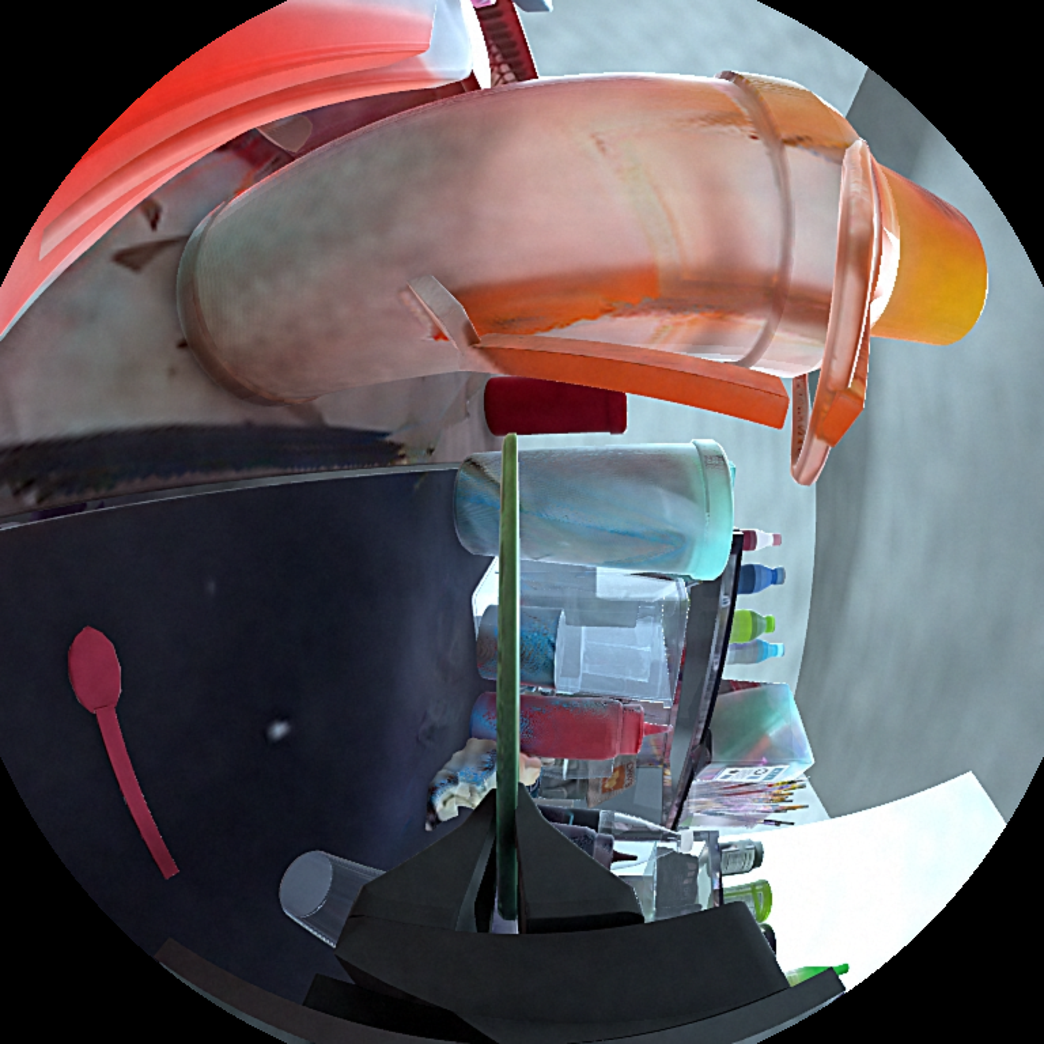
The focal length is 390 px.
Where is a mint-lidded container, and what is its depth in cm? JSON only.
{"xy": [594, 513], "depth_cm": 29.3}
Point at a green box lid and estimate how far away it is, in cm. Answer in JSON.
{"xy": [507, 661], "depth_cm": 10.6}
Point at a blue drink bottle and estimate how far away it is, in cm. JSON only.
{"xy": [756, 575], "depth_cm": 59.3}
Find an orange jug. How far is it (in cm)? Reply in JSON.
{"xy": [734, 201], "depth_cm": 6.9}
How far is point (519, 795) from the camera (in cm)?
9.8
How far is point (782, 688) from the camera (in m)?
0.54
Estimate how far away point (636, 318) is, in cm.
11.0
